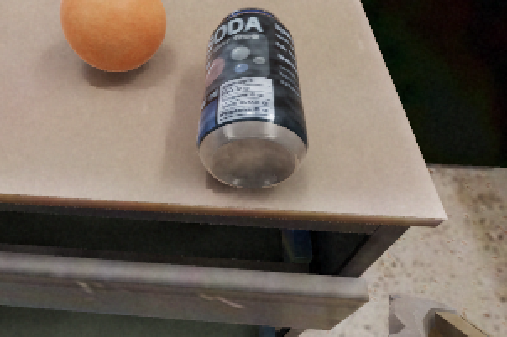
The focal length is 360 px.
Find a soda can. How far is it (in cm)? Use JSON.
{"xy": [271, 111], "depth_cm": 18.9}
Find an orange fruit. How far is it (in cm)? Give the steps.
Location: (128, 22)
Opposite edges: (60, 20), (165, 20)
Span in the image = 165 - 60 = 105 px
Physical span ~ 7.6 cm
Distance from the camera = focal length * physical span / span in the image = 360 * 7.6 / 105 = 26.1 cm
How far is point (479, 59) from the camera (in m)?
0.897
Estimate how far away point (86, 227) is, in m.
0.428
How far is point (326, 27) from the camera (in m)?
0.350
